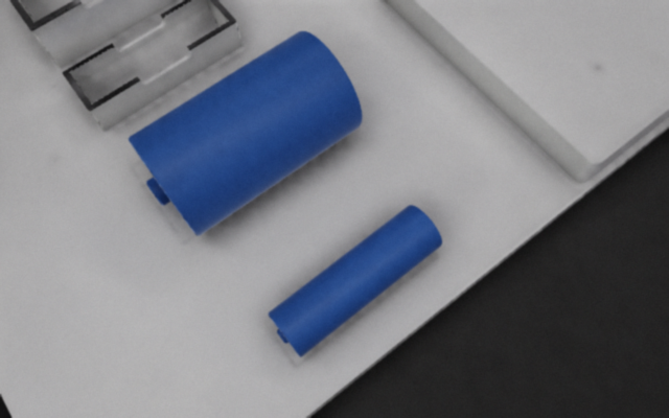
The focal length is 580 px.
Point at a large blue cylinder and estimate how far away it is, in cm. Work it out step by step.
Pixel: (283, 130)
Opposite edges: (153, 193), (345, 73)
Apparent span = √((345 - 153)² + (193 - 73)²) = 226 px
True span ≈ 6.1 cm
Depth = focal length · true span / apparent span = 580 · 6.1 / 226 = 15.7 cm
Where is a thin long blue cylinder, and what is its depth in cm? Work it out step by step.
Pixel: (337, 293)
Opposite edges: (281, 337), (432, 221)
Apparent span = √((432 - 281)² + (337 - 221)²) = 190 px
True span ≈ 5.0 cm
Depth = focal length · true span / apparent span = 580 · 5.0 / 190 = 15.3 cm
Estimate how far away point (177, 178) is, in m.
0.15
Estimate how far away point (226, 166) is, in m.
0.15
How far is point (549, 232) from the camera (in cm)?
17.5
